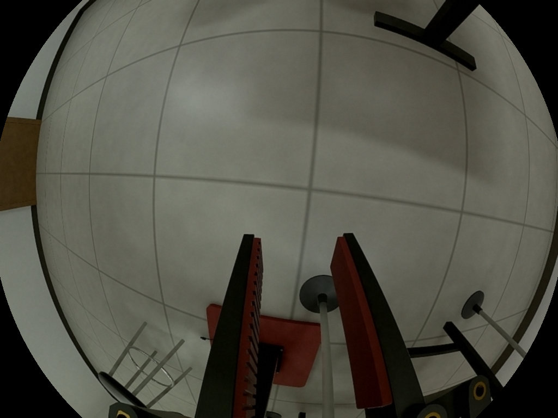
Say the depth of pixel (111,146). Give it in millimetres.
699 millimeters
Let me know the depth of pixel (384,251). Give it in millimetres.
586 millimeters
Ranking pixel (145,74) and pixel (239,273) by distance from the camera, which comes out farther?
Pixel (145,74)
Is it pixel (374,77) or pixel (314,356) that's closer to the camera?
Pixel (374,77)
